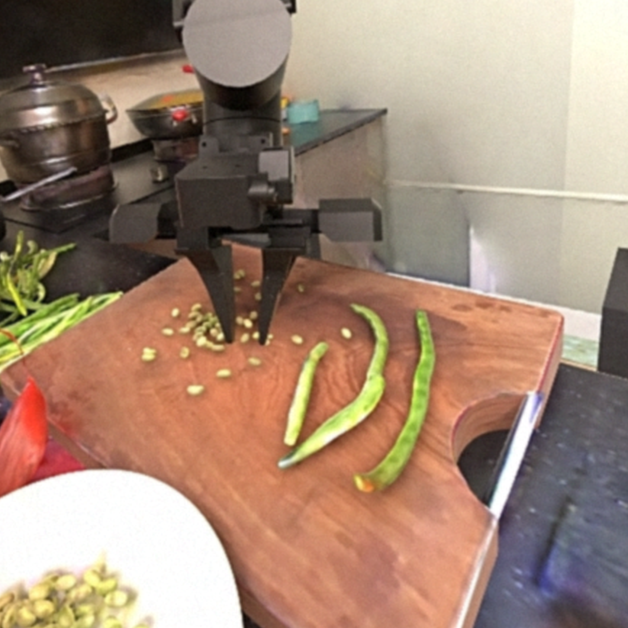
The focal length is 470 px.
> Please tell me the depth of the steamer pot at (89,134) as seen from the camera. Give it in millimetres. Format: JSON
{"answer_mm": 887}
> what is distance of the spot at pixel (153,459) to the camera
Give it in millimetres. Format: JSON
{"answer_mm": 337}
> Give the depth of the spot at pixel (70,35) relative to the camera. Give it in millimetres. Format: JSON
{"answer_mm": 967}
